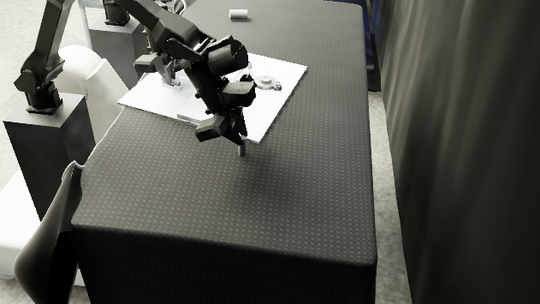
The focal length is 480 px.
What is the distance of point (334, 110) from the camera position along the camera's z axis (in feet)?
4.021

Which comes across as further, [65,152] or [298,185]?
[65,152]

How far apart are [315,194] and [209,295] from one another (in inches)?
11.66

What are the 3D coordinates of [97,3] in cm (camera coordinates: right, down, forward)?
(-87.5, -74.9, 240.3)

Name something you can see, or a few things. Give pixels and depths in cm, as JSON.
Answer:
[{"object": "large grey gear", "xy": [269, 82], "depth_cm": 127.4}]

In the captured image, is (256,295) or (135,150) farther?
(135,150)

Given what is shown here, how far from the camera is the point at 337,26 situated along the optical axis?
5.292ft

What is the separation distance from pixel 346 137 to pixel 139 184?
0.492 m

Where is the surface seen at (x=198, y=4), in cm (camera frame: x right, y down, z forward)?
(-25.3, -52.4, 169.1)

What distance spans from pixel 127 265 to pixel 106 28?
874 millimetres

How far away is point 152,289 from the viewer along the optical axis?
3.181 feet

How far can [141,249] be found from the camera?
903mm

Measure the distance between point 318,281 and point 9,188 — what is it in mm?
1323

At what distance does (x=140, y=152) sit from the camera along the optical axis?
3.470 ft

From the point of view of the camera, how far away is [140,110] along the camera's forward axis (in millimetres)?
1177

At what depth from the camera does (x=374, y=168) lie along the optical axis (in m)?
2.270

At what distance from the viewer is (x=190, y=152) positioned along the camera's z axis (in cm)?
106.5
